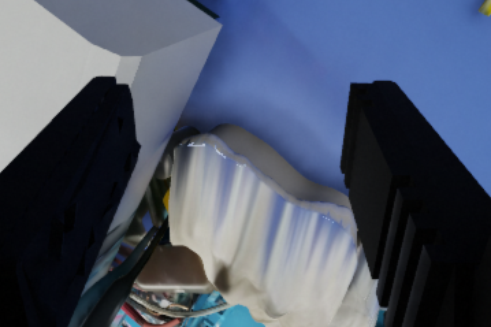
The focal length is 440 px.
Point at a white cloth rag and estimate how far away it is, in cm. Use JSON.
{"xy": [220, 179], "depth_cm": 23.9}
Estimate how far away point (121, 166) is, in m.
0.07
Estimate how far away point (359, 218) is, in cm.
6.2
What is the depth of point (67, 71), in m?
0.15
